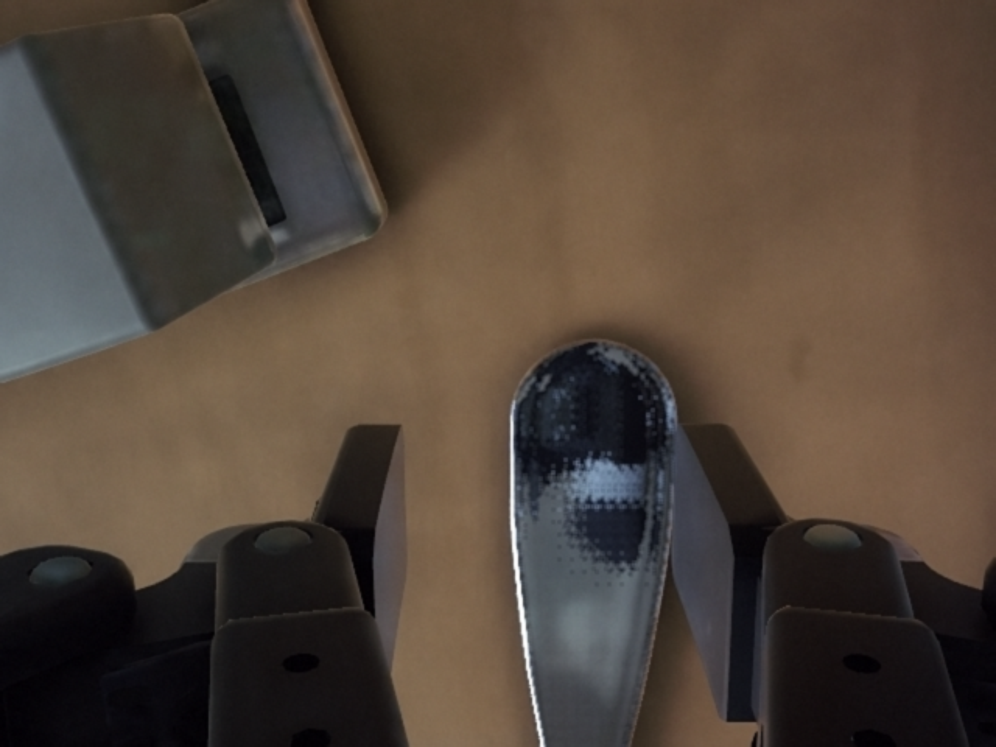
Q: In order to align with the spot at (256,336), should the arm translate left or right?
A: Left.
Q: The metal cutlery handle: lateral and vertical shift needed to align the TCP?
A: 0.4 in to the right and 1.2 in down.
Q: Compute the x-y correction (gripper frame, no approach) needed to point the gripper at the spot at (257,326).
A: 1.7 in to the left and 0.6 in up.
